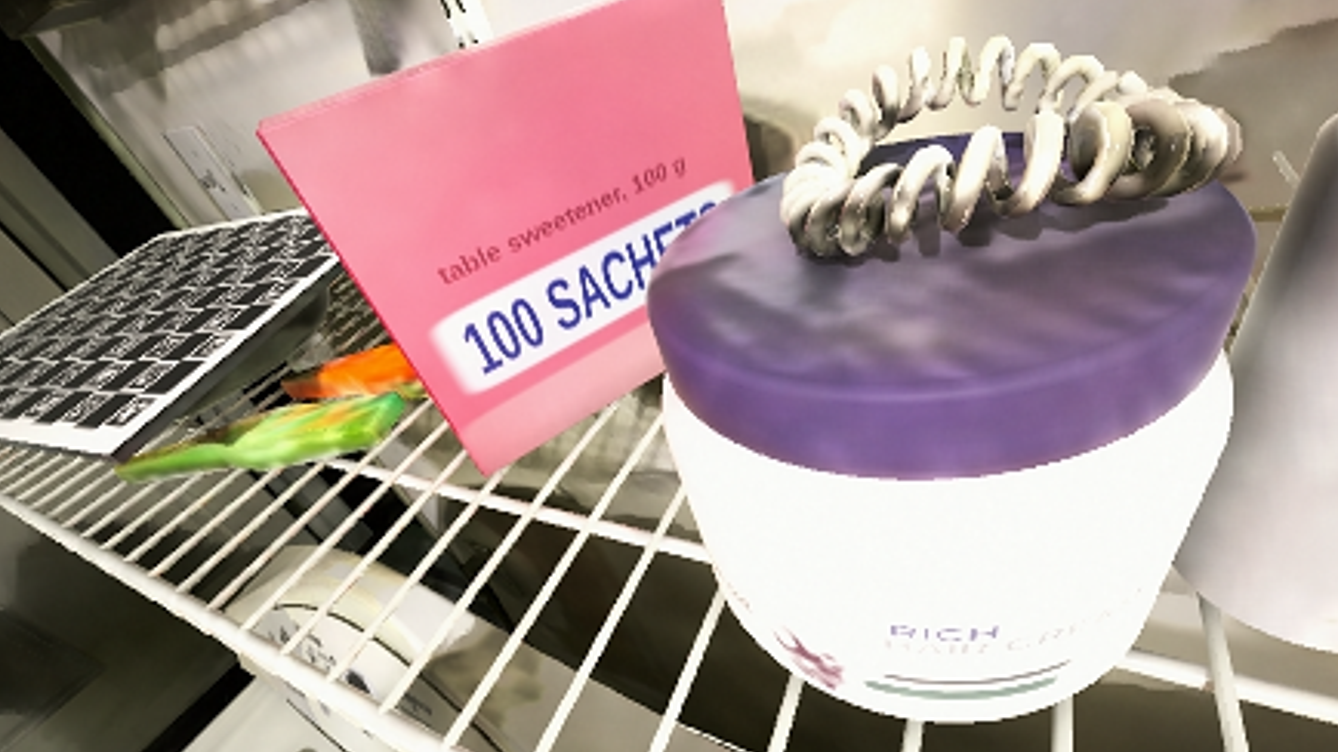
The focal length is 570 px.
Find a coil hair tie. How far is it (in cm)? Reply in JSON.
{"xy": [1179, 143], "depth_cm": 6.5}
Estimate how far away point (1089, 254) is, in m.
0.08
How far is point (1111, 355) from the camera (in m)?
0.07
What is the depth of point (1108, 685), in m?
0.54
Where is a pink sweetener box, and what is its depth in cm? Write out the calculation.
Position in the image: (516, 340)
Edge pixels: (367, 301), (751, 163)
Span in pixels = √((751 − 367)² + (301 − 163)²) = 408 px
True span ≈ 14.5 cm
Depth = focal length × true span / span in pixels = 570 × 14.5 / 408 = 20.3 cm
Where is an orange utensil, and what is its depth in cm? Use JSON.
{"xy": [340, 380], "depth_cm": 29.4}
